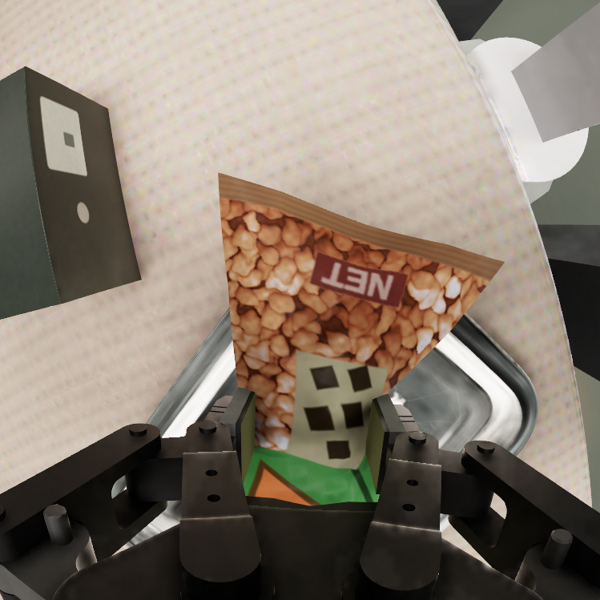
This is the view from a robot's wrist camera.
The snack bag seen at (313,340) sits 12.8 cm from the camera.
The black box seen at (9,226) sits 14.3 cm from the camera.
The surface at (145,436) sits 10.2 cm from the camera.
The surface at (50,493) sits 7.0 cm from the camera.
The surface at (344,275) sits 12.8 cm from the camera.
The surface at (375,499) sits 14.1 cm from the camera.
